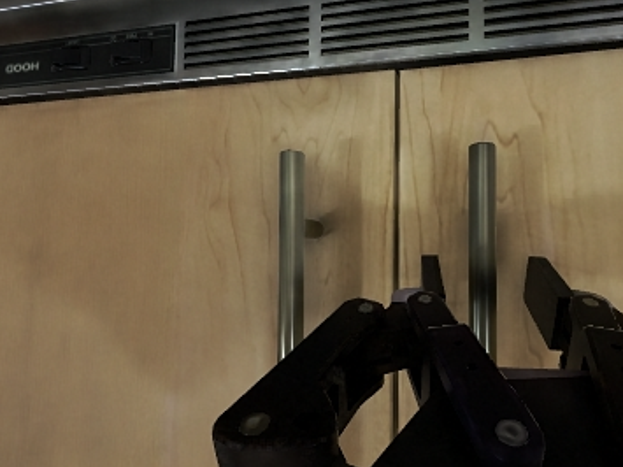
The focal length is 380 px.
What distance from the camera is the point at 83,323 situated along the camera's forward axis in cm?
28.8

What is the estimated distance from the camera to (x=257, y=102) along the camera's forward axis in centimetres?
24.1

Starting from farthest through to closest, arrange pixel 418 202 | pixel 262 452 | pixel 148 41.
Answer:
pixel 148 41
pixel 418 202
pixel 262 452

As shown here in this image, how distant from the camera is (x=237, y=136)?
245mm

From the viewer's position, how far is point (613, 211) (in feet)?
0.503

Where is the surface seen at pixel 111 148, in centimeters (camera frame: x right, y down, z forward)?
(-11.9, -5.5, 28.5)

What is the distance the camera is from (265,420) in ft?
0.260

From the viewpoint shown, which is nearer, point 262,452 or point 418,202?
point 262,452

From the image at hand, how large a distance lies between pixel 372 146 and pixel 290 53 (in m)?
0.078

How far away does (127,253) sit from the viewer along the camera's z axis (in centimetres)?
27.6

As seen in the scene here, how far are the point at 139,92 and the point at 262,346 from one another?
0.604 ft

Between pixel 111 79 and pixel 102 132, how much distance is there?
0.111 ft

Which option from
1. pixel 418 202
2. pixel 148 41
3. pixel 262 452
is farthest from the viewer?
pixel 148 41

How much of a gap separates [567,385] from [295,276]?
0.129 m

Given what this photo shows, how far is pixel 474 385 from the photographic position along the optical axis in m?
0.073

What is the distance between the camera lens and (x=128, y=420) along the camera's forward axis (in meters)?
0.269

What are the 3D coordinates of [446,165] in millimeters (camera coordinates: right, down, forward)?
(73, -36, 191)

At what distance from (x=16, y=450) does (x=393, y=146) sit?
0.313 m

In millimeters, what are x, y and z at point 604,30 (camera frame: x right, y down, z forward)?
(140, -97, 154)

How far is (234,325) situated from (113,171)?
0.425ft

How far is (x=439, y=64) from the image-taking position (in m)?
0.198

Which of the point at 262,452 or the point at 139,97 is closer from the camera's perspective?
the point at 262,452
